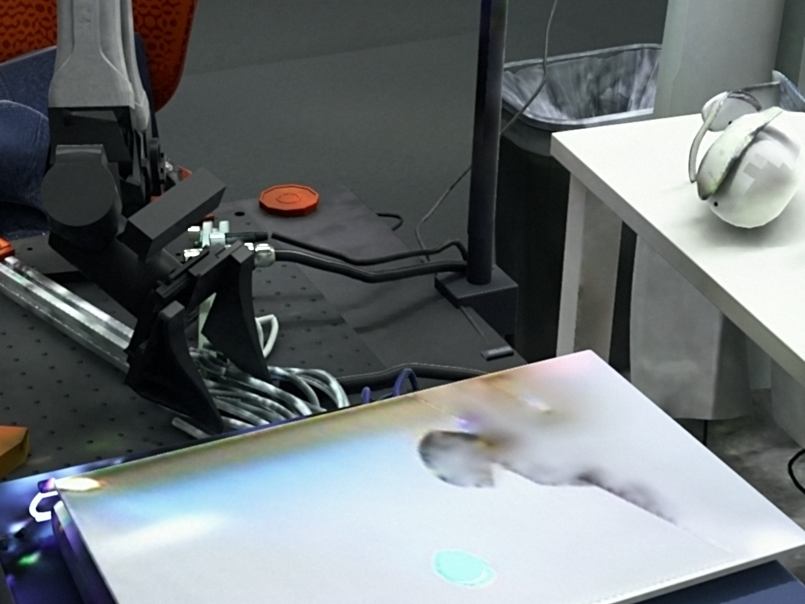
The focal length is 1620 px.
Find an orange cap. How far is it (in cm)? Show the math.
Pixel: (289, 196)
Endpoints: (259, 200), (318, 200)
Apparent span = 318 − 259 = 59 px
Real span ≈ 6.2 cm
Depth = focal length × real span ÷ apparent span = 1620 × 6.2 ÷ 59 = 170.2 cm
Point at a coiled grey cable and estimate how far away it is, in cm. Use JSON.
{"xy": [219, 392], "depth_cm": 130.7}
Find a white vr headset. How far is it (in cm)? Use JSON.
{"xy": [751, 197], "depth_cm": 159.7}
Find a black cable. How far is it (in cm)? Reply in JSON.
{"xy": [293, 254], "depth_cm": 143.7}
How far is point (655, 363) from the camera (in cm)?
249.1
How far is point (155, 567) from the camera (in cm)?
95.5
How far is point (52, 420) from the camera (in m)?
1.333
